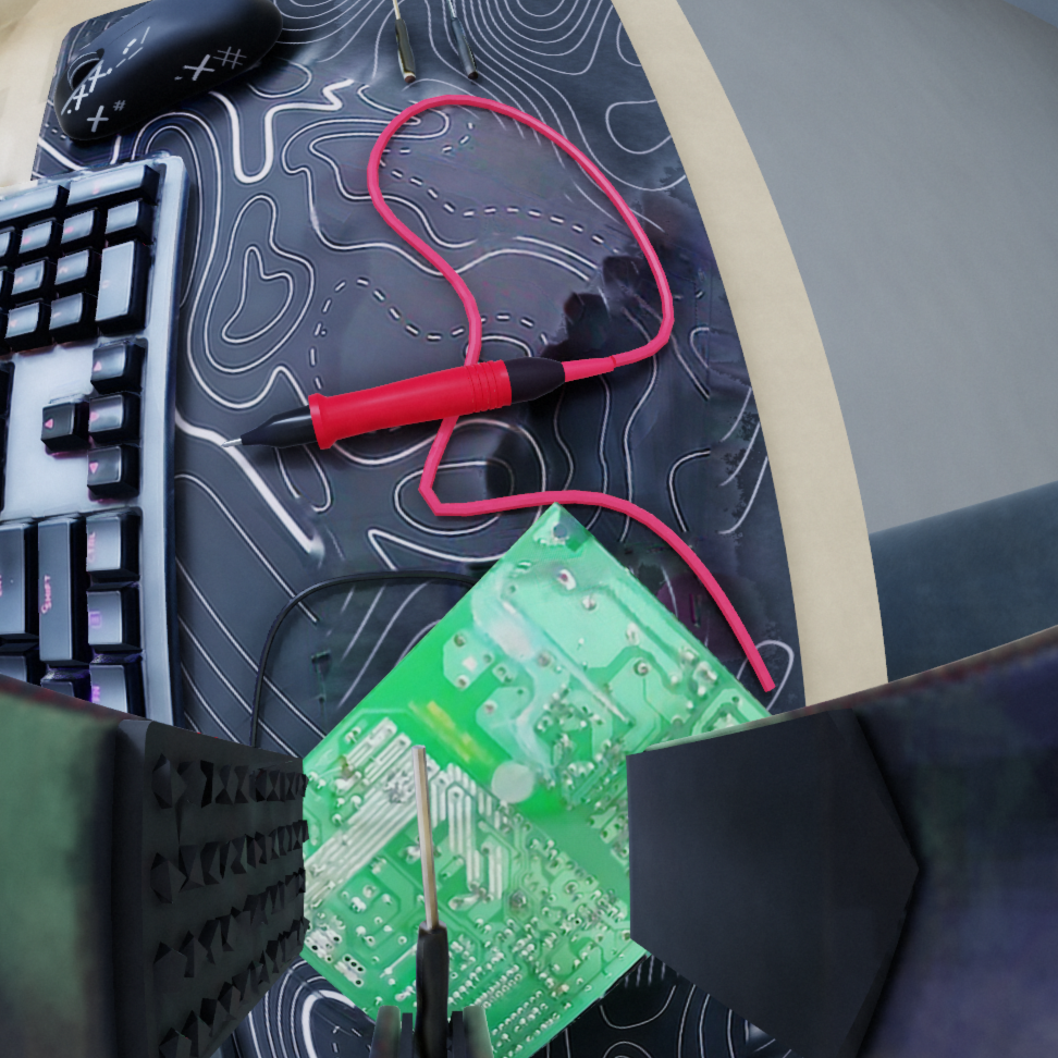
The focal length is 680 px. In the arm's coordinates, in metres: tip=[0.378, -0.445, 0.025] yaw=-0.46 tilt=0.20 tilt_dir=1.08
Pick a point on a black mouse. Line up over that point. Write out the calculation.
Black mouse: at (201, 56)
Where the gripper would land: (429, 934)
Error right in the image ≈ -0.102 m
Error up in the image ≈ 0.334 m
Image right, in the arm's axes = (cos(yaw), sin(yaw)) = (cos(-0.46), sin(-0.46)) = (0.896, -0.444)
Image up, in the arm's axes = (-sin(yaw), cos(yaw)) = (0.444, 0.896)
Move = error right × image right + error up × image up = -0.102 × (0.896, -0.444) + 0.334 × (0.444, 0.896) = (0.057, 0.345) m
Target = tip + move = (0.378, -0.445) + (0.057, 0.345) = (0.435, -0.100) m
Length of the move = √(0.057² + 0.345²) = 0.350 m
Already lined up (within 0.02 m)? 0.350 ≥ 0.02, so no
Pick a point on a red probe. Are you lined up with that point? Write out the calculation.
Red probe: at (486, 378)
Where the gripper would land: (429, 934)
Error right in the image ≈ 0.019 m
Error up in the image ≈ 0.170 m
Image right, in the arm's axes = (cos(yaw), sin(yaw)) = (cos(-0.46), sin(-0.46)) = (0.896, -0.444)
Image up, in the arm's axes = (-sin(yaw), cos(yaw)) = (0.444, 0.896)
Move = error right × image right + error up × image up = 0.019 × (0.896, -0.444) + 0.170 × (0.444, 0.896) = (0.093, 0.144) m
Target = tip + move = (0.378, -0.445) + (0.093, 0.144) = (0.471, -0.301) m
Length of the move = √(0.093² + 0.144²) = 0.171 m
Lined up (within 0.02 m)? 0.171 ≥ 0.02, so no
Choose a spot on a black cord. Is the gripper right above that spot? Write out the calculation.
Black cord: at (255, 711)
Where the gripper would land: (429, 934)
Error right in the image ≈ -0.059 m
Error up in the image ≈ 0.058 m
Image right, in the arm's axes = (cos(yaw), sin(yaw)) = (cos(-0.46), sin(-0.46)) = (0.896, -0.444)
Image up, in the arm's axes = (-sin(yaw), cos(yaw)) = (0.444, 0.896)
Move = error right × image right + error up × image up = -0.059 × (0.896, -0.444) + 0.058 × (0.444, 0.896) = (-0.027, 0.078) m
Target = tip + move = (0.378, -0.445) + (-0.027, 0.078) = (0.351, -0.367) m
Length of the move = √((-0.027)² + 0.078²) = 0.083 m
Lined up (within 0.02 m)? 0.083 ≥ 0.02, so no
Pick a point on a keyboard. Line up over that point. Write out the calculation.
Keyboard: at (25, 297)
Where the gripper would land: (429, 934)
Error right in the image ≈ -0.154 m
Error up in the image ≈ 0.207 m
Image right, in the arm's axes = (cos(yaw), sin(yaw)) = (cos(-0.46), sin(-0.46)) = (0.896, -0.444)
Image up, in the arm's axes = (-sin(yaw), cos(yaw)) = (0.444, 0.896)
Move = error right × image right + error up × image up = -0.154 × (0.896, -0.444) + 0.207 × (0.444, 0.896) = (-0.046, 0.254) m
Target = tip + move = (0.378, -0.445) + (-0.046, 0.254) = (0.332, -0.191) m
Length of the move = √((-0.046)² + 0.254²) = 0.258 m
Already lined up (within 0.02 m)? 0.258 ≥ 0.02, so no
